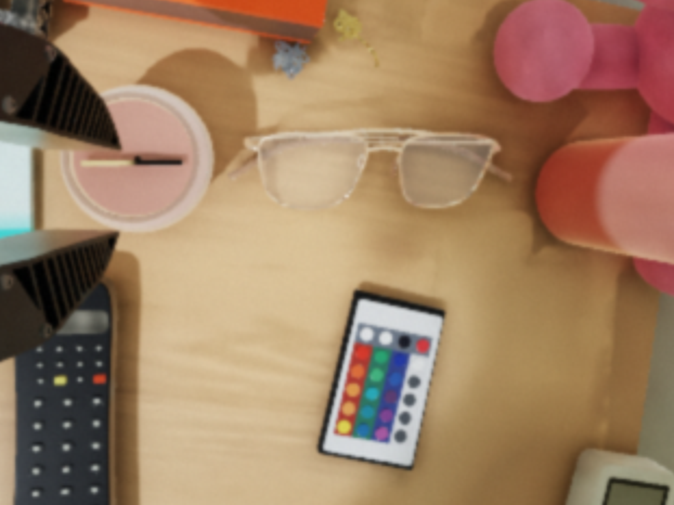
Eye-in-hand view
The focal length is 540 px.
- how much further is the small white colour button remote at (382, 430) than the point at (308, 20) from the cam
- 0.072 metres
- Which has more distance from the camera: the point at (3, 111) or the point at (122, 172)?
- the point at (122, 172)
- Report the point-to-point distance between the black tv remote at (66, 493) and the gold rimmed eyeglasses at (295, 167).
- 0.196 metres
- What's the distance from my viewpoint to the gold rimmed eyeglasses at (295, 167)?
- 0.278 metres
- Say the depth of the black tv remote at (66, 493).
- 0.269 metres
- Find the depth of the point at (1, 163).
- 0.249 metres
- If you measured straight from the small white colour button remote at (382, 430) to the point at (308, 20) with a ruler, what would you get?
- 0.223 metres
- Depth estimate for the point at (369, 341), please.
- 0.306 metres
